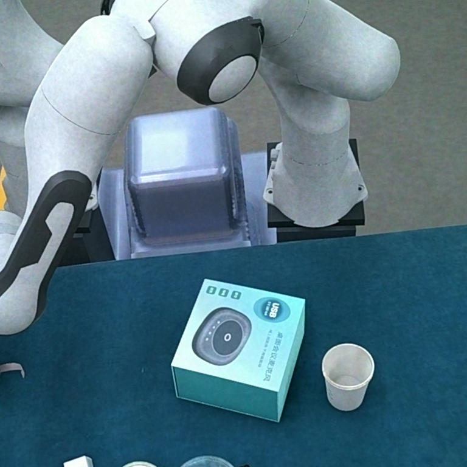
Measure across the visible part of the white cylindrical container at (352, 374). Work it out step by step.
True span ~ 6.5 cm
Edges: (324, 377), (371, 377)
Span in pixels = 371 - 324 = 47 px
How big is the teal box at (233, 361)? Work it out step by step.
True span ~ 18.9 cm
Edges: (222, 408), (252, 288)
Span in pixels = sqrt((252 - 222)**2 + (408 - 288)**2) = 124 px
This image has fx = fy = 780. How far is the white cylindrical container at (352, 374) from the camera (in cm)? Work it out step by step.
Distance = focal length * true span / span in pixels = 780 * 6.5 / 47 = 107.9 cm
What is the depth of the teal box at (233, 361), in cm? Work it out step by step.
Distance = focal length * true span / span in pixels = 780 * 18.9 / 124 = 118.9 cm
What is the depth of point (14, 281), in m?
0.96
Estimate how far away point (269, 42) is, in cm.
99.3
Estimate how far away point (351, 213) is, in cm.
139.0
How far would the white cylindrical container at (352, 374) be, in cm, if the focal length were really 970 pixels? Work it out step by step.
Distance = focal length * true span / span in pixels = 970 * 6.5 / 47 = 134.1 cm
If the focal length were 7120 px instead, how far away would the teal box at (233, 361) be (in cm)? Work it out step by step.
Distance = focal length * true span / span in pixels = 7120 * 18.9 / 124 = 1085.2 cm
